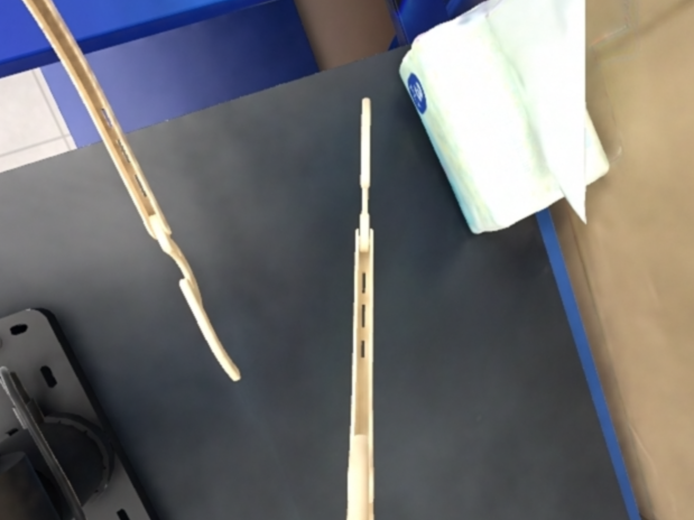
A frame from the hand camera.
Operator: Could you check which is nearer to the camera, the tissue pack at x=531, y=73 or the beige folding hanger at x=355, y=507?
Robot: the beige folding hanger
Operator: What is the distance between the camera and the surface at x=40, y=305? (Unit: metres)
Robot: It's roughly 0.279 m from the lens.
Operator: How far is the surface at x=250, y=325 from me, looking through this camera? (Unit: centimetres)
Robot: 29.8 cm.
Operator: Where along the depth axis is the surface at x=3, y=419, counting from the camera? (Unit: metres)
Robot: It's about 0.265 m away.
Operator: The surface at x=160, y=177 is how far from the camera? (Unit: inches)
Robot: About 11.5 in from the camera.
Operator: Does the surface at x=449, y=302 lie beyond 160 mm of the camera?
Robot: Yes
